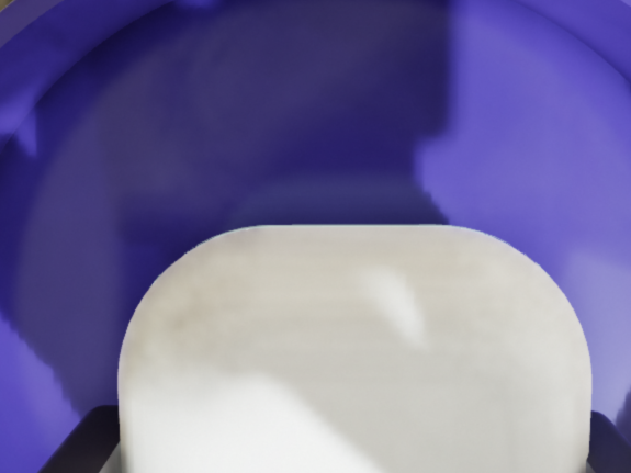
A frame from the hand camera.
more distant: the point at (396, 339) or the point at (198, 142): the point at (198, 142)
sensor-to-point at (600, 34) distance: 8 cm
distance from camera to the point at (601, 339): 10 cm
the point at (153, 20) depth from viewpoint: 9 cm
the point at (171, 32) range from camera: 9 cm
